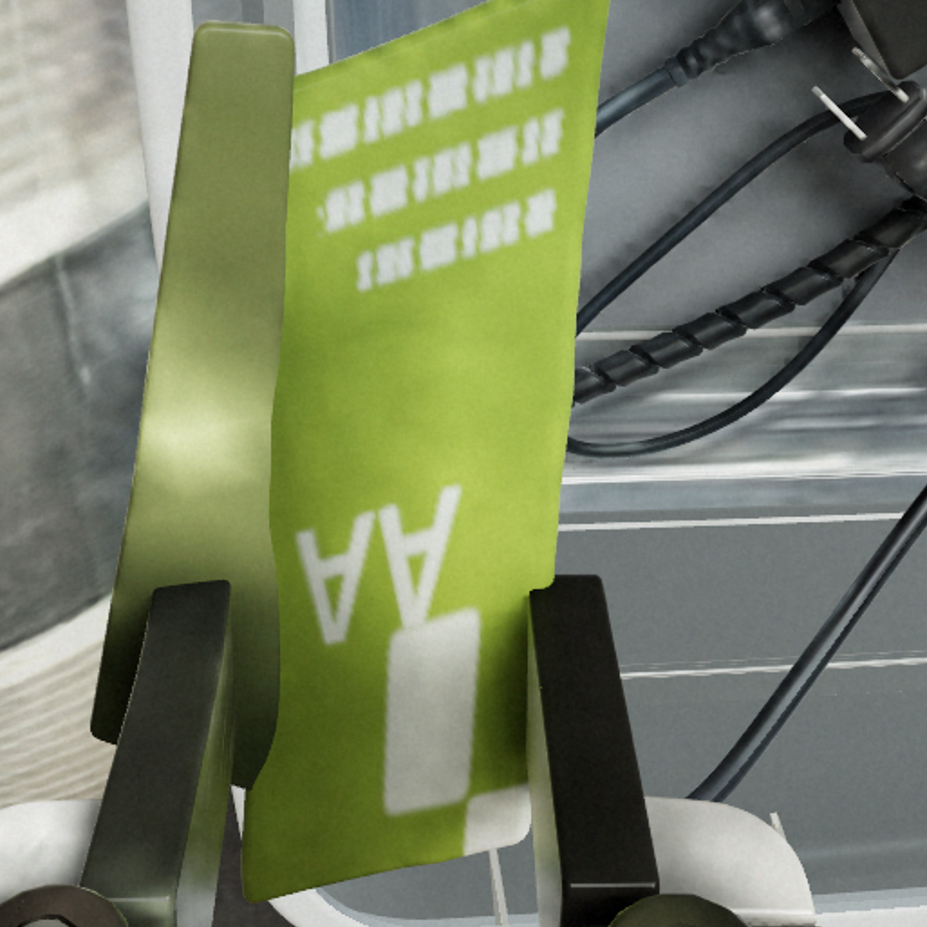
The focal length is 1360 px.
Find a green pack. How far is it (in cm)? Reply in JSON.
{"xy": [337, 411], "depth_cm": 12.1}
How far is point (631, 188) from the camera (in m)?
0.344
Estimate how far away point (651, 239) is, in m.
0.352
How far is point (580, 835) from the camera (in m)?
0.102
